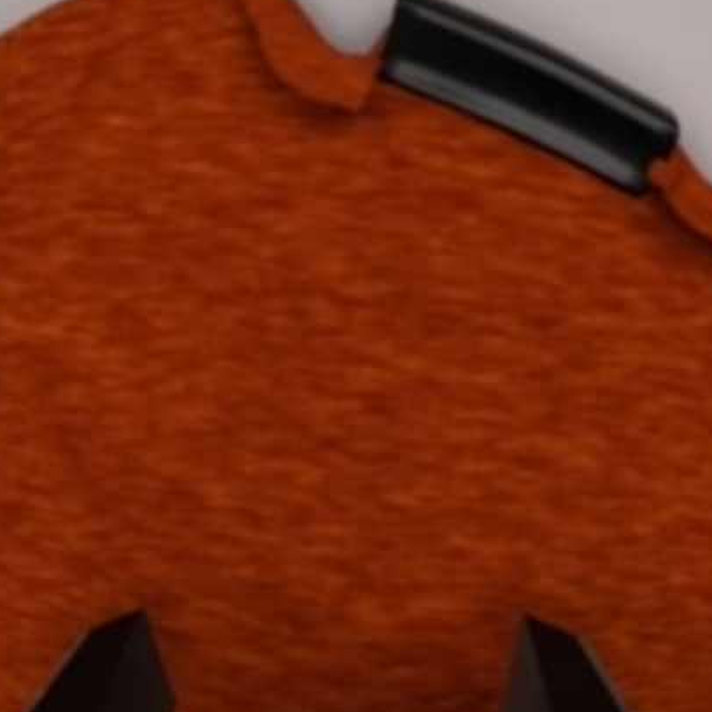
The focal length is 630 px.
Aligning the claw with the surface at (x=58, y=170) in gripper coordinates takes 4.7 centimetres to the left and 7.2 centimetres up.
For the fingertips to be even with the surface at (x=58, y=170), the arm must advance 3.7 centimetres.
